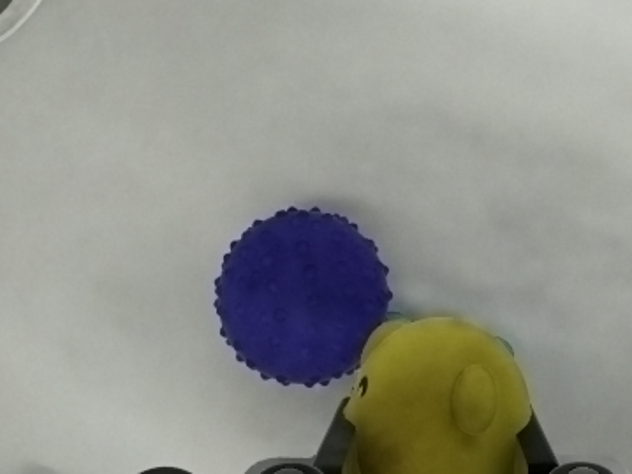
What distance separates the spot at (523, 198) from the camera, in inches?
10.1 inches
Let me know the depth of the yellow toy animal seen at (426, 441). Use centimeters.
8.4 centimeters
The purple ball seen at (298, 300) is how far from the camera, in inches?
8.1 inches
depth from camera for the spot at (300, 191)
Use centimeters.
28.7 centimeters
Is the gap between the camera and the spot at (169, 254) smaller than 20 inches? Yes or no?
yes
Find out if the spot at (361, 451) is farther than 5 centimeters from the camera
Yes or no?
yes
